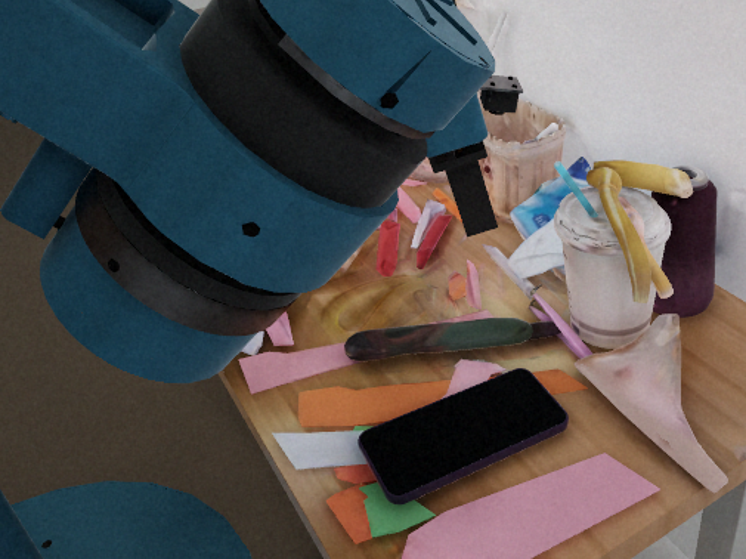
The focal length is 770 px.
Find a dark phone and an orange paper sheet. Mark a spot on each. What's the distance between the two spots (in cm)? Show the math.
Dark phone: at (395, 451), depth ≈ 55.2 cm
Orange paper sheet: at (344, 411), depth ≈ 60.2 cm
Offset across the image ≈ 4.8 cm
Depth offset = 60.2 - 55.2 = 5.0 cm
Total distance = sqrt(offset across the image^2 + depth offset^2) = sqrt(4.8^2 + 5.0^2) = 6.9 cm
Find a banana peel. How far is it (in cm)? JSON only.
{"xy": [609, 190], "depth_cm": 57.6}
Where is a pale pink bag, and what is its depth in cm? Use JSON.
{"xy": [653, 392], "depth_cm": 56.9}
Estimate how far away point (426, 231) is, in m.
0.813
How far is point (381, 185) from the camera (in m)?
0.230
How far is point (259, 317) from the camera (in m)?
0.251
